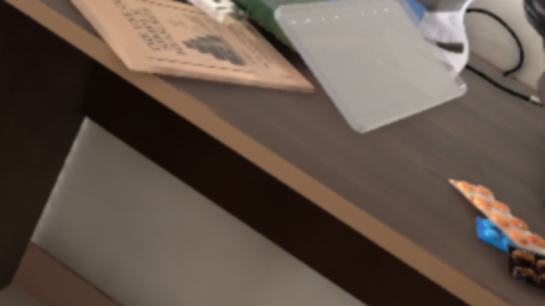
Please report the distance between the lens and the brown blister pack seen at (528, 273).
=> roughly 74.3 cm
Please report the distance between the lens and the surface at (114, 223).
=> roughly 155.4 cm
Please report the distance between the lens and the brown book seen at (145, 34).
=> roughly 79.1 cm
